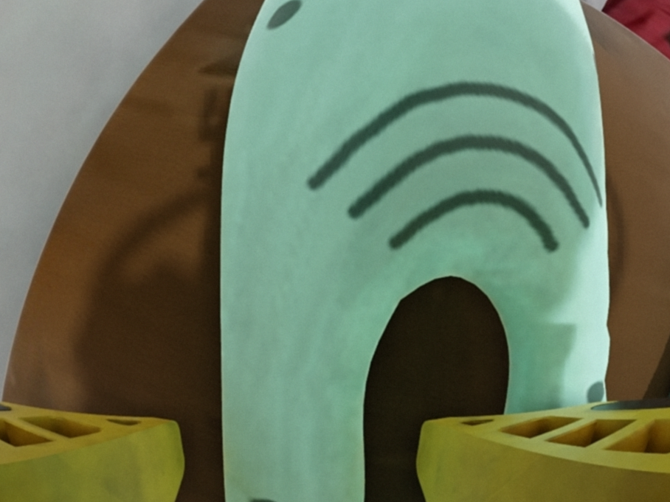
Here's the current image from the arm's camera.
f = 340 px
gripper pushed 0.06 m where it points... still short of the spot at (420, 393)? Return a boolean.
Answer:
False
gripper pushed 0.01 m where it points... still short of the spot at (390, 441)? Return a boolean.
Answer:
True
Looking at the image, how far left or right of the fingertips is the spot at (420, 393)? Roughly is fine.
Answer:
3 cm to the right.
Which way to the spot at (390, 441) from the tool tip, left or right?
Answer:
Right.
